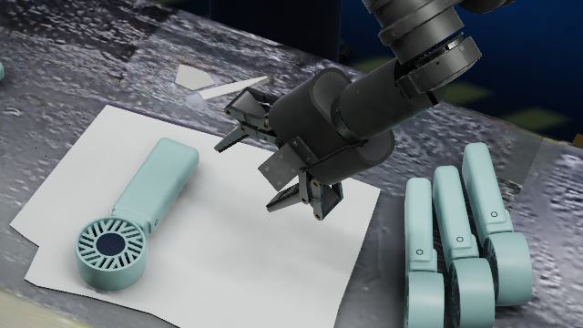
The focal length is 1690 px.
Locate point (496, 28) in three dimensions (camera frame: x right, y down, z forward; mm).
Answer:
(341, -224, 2808)

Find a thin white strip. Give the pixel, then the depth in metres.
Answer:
(239, 86), 1.736 metres

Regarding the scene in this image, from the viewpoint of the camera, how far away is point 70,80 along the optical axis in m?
1.74

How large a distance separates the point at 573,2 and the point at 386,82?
1601 millimetres

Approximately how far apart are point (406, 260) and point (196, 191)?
223 millimetres

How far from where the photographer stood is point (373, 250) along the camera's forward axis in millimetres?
1617

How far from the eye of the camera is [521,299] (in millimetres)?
1546

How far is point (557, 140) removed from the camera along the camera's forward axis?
1.70 metres

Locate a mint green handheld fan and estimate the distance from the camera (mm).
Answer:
(136, 211), 1599 mm

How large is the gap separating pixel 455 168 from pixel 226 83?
0.876 ft

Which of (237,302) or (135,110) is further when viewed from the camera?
(135,110)

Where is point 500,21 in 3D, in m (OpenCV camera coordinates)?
(0.348, -0.237, 2.818)

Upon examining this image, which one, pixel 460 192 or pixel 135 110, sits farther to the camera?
pixel 135 110

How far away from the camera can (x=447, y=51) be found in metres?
1.26

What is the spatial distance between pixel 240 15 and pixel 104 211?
1.984ft

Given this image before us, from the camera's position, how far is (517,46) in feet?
9.13

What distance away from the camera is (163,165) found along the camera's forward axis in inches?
64.51

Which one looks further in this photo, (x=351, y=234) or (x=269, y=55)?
(x=269, y=55)

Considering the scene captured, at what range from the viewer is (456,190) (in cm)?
160.3
